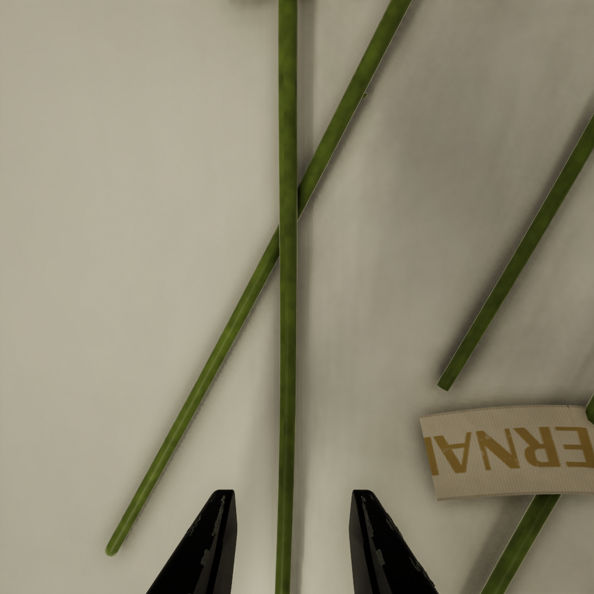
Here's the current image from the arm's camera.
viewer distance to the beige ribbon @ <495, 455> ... 0.111m.
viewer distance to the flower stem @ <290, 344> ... 0.123m.
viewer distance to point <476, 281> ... 0.134m.
